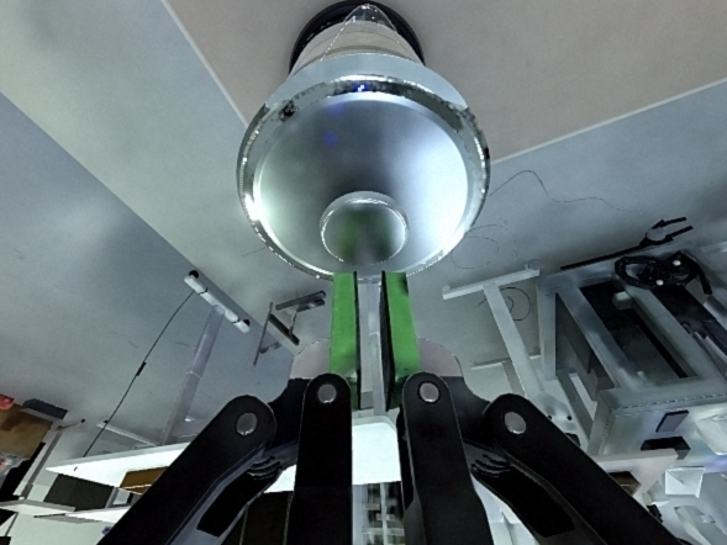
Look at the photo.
pixel 617,135 distance from viewpoint:
1192 mm.
pixel 152,95 ↔ pixel 664,220 distance:
2224 mm.
range to pixel 653,433:
1280 mm.
distance pixel 617,135 to pixel 653,433:
1133 mm.
farther item, pixel 664,220 vs pixel 697,94:
Pixel 664,220.
straight-line distance pixel 521,245 to pixel 697,94:
795 mm.
